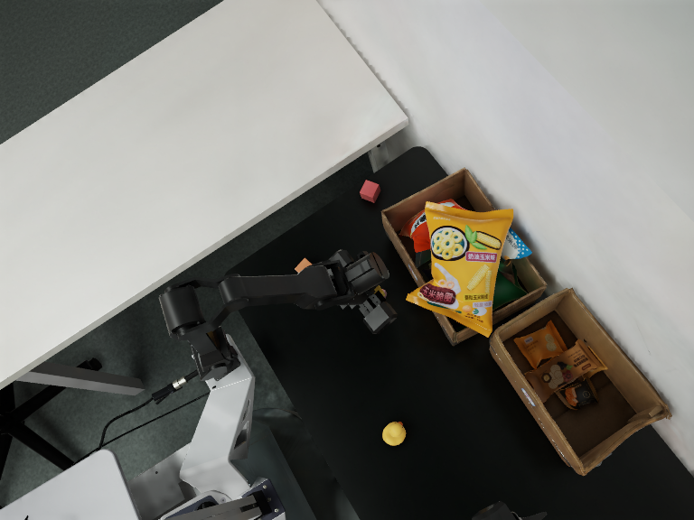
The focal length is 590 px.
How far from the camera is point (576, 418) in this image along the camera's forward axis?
118.4cm

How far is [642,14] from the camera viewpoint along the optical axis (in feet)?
1.68

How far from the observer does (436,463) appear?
1.22 meters

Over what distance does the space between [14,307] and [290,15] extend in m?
1.00

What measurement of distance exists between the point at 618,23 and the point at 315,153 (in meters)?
0.91

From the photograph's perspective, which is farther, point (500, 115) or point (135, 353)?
point (135, 353)

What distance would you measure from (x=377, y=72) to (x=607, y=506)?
1077 millimetres

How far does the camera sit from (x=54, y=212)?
4.852 feet

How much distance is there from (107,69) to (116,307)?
1589 millimetres

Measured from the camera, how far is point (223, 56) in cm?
152.5

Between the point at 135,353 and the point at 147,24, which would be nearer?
the point at 135,353

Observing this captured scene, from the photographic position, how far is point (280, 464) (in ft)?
5.40

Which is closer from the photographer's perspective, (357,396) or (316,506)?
(357,396)

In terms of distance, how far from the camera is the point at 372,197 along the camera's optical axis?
4.511ft

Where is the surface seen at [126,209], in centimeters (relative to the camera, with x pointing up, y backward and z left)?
(12.4, -144.4, 54.5)

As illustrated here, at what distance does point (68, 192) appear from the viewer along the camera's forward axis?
58.62 inches

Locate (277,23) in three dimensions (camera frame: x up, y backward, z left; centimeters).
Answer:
(61.5, -152.4, 18.0)
